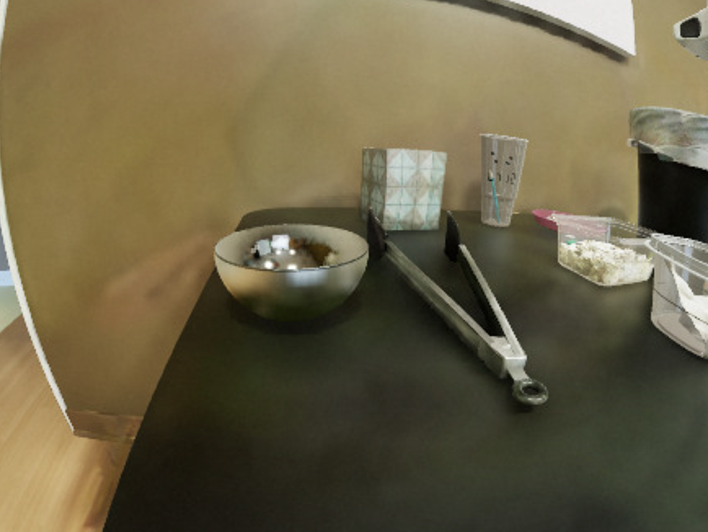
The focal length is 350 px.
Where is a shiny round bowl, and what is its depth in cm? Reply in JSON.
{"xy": [320, 276], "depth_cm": 22.8}
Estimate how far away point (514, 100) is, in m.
0.71
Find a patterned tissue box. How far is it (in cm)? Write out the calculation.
Location: (397, 195)
Edge pixels: (400, 230), (404, 148)
Span in pixels = √((404 - 400)² + (230 - 148)²) = 82 px
Real span ≈ 13.2 cm
Distance from the camera = focal length × real span / span in pixels = 350 × 13.2 / 82 = 56.3 cm
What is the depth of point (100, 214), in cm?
66.9
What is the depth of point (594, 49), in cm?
67.1
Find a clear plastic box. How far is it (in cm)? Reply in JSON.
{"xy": [601, 242], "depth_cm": 35.0}
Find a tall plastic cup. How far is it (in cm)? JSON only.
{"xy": [506, 175], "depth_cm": 58.9}
